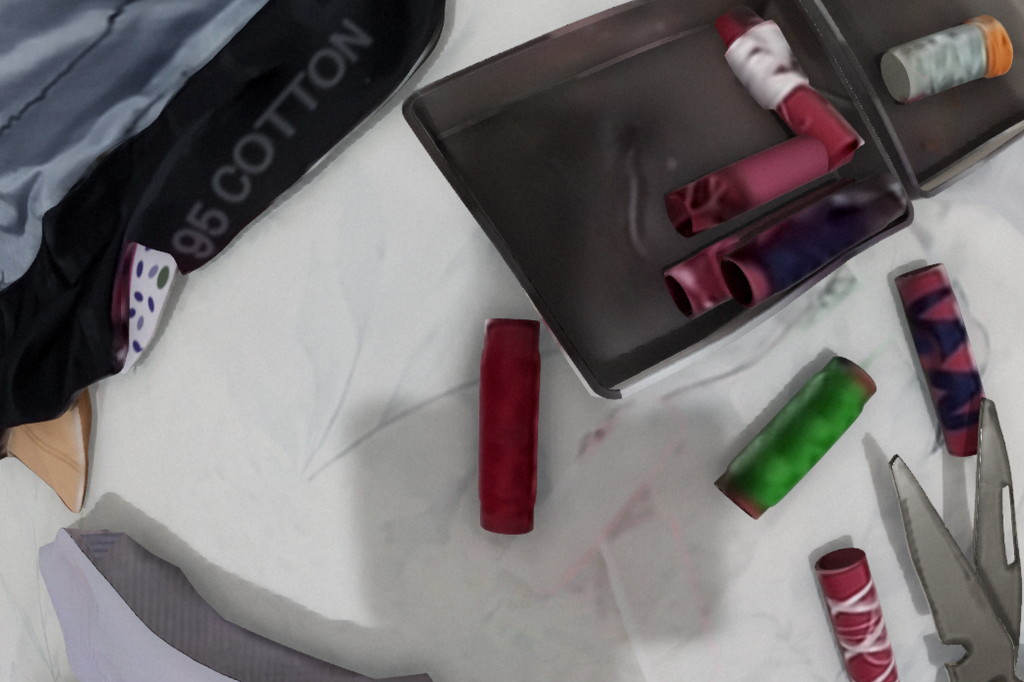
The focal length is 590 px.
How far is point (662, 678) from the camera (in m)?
0.160
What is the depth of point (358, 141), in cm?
16.7
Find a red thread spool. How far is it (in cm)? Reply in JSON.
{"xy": [506, 457], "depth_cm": 14.8}
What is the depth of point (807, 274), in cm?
12.5
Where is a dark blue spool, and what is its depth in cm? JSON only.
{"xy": [758, 276], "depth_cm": 11.9}
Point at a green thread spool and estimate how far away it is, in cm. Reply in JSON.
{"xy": [781, 449], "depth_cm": 14.5}
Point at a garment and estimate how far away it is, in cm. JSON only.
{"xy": [123, 275], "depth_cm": 15.0}
